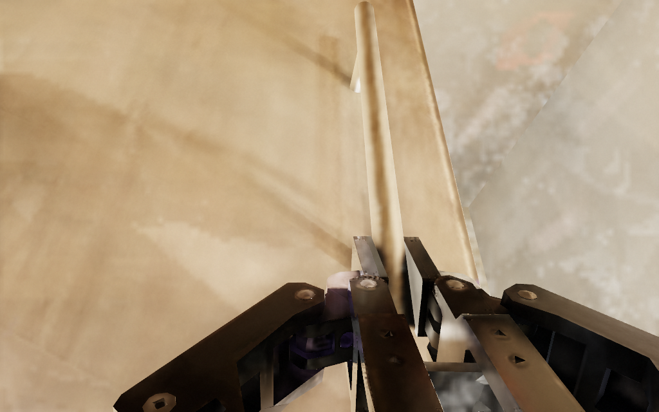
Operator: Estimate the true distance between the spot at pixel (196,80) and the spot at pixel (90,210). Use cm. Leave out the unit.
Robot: 10.1
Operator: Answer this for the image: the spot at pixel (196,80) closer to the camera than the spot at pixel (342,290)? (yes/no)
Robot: No
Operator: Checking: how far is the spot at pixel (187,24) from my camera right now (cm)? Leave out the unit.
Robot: 27.7
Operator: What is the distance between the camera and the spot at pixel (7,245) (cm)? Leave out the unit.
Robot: 17.0
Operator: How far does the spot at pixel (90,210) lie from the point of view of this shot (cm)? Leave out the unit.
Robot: 18.5
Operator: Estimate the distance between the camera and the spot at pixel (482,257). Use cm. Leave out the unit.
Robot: 94.8
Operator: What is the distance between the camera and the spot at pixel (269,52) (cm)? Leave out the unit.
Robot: 27.1
